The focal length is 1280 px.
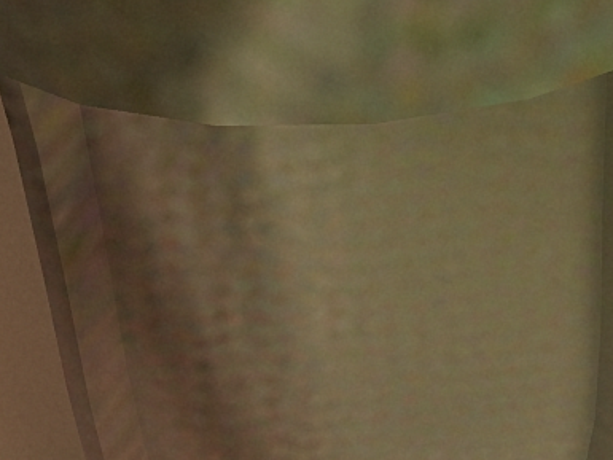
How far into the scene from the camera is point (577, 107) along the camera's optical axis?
0.476 feet

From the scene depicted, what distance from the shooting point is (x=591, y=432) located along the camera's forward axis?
0.18m

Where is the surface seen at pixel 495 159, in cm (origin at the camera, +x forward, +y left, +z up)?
(14.9, -2.2, 0.8)

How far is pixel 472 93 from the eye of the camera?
0.296 feet

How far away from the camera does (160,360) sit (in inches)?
6.54

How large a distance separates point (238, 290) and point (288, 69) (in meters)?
0.07

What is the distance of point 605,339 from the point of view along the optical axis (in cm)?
16.5

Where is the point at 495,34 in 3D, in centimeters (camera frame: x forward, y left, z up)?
(8.9, -1.3, 1.4)

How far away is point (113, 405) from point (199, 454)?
0.056 ft

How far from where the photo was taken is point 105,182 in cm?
14.9

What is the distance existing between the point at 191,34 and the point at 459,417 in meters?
0.10

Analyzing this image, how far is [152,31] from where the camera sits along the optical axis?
9.0 cm

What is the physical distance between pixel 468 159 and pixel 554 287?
0.02 metres

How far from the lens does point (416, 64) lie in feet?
0.29

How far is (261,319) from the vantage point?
16.2 centimetres

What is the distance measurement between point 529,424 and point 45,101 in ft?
0.26

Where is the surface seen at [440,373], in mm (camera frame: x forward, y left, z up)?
(169, -17, -19)

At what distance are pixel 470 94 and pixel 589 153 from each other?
2.46 inches
